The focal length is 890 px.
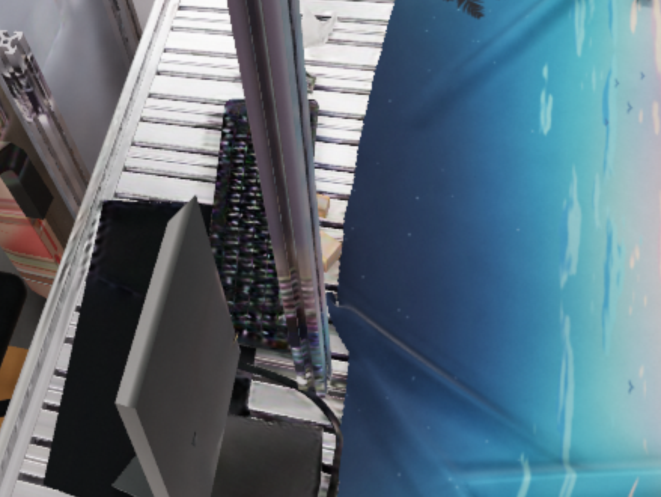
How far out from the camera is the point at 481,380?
97.9cm

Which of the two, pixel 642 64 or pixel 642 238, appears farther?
pixel 642 64

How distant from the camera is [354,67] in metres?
1.195

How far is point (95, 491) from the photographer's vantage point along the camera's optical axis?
3.038ft

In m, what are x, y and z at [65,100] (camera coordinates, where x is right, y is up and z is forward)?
(-0.451, 0.254, 1.462)

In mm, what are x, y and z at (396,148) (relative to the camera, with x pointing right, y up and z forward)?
(78, 124, 1118)

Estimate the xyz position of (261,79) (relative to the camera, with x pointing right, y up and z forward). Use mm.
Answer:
(-40, 99, 516)

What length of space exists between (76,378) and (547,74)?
68.5 centimetres

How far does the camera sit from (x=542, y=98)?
1146 millimetres

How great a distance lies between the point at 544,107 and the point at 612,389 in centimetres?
35.3

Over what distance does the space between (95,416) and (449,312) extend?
0.403 metres

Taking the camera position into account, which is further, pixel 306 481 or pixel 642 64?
pixel 642 64

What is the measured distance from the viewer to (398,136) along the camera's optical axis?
112.7 cm

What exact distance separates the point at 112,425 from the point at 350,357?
0.268 meters

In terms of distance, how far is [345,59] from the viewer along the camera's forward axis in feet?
3.905

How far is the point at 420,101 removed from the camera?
115.0cm

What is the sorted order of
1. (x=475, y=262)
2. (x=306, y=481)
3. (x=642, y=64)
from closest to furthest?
1. (x=306, y=481)
2. (x=475, y=262)
3. (x=642, y=64)

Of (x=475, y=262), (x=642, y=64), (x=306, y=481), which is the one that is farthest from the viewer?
(x=642, y=64)

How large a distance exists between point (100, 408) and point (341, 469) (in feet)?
0.873

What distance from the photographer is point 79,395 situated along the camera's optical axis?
975 millimetres

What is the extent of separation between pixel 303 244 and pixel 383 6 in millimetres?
655

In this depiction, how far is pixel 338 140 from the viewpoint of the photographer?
1.141 meters
